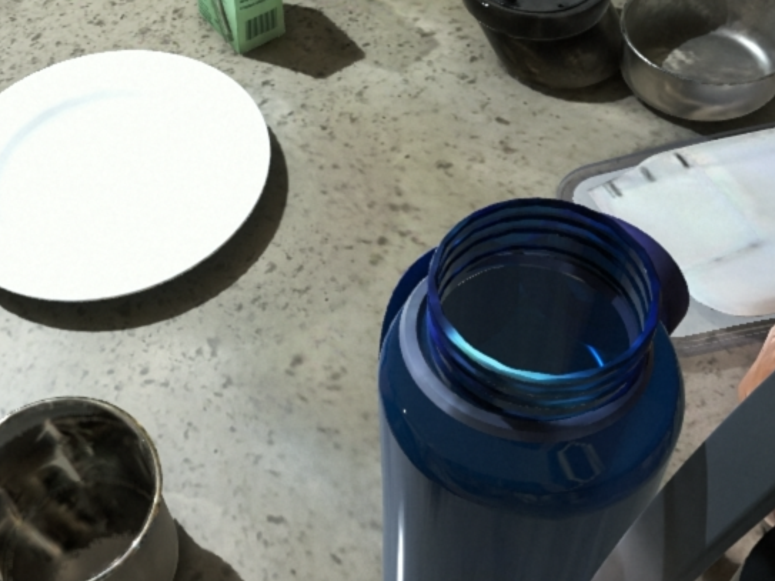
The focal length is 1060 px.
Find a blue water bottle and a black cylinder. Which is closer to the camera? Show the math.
Blue water bottle: at (498, 510), depth: about 29.7 cm
Black cylinder: at (558, 37), depth: about 69.2 cm
Comparison: 29.7 < 69.2
Closer: blue water bottle
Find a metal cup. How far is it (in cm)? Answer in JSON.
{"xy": [102, 534], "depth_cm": 55.6}
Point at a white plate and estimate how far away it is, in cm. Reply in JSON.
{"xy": [33, 211], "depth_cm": 69.9}
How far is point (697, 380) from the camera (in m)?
0.57
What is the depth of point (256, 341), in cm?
62.1
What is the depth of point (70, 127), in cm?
74.4
